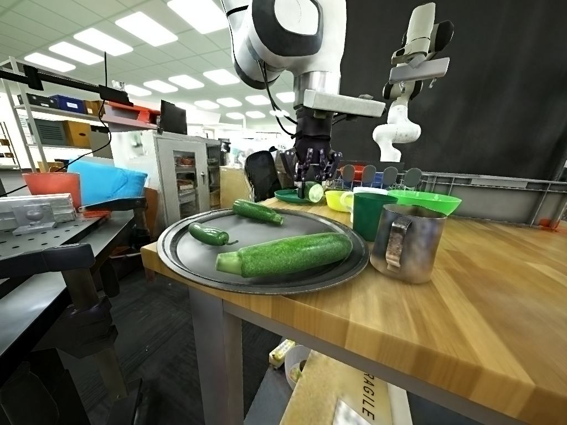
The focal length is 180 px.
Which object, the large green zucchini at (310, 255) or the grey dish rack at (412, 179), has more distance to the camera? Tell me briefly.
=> The farther one is the grey dish rack.
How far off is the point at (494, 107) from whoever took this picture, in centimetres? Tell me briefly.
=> The depth is 114 cm.
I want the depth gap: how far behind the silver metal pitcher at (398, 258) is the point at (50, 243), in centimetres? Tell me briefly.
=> Something like 5 cm.
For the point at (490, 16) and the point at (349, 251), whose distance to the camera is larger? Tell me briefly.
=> The point at (490, 16) sits farther back.
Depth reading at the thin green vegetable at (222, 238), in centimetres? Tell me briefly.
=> Around 26 cm.
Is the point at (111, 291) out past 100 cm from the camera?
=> no
